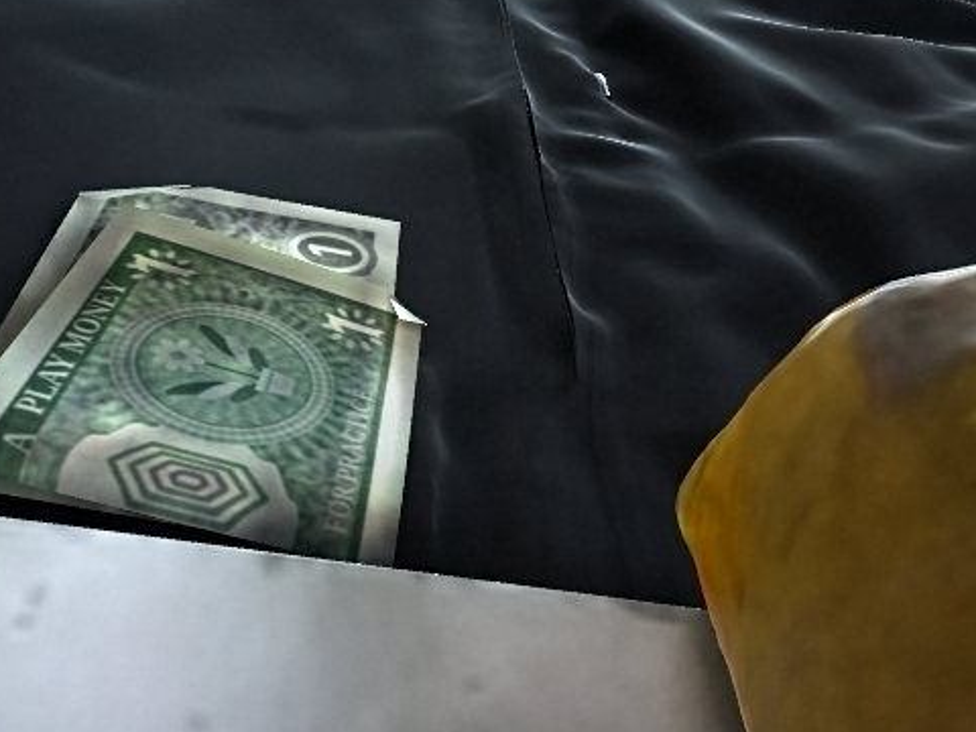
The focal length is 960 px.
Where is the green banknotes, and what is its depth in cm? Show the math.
Location: (285, 417)
Endpoints: (4, 320), (412, 400)
Size in the image = √((412 - 4)² + (400 - 320)²) = 416 px
Real size ≈ 6.7 cm
Depth = focal length · real size / size in the image = 960 · 6.7 / 416 = 15.5 cm
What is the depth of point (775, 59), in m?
0.286
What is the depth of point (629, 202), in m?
0.222
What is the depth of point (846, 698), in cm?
8.7
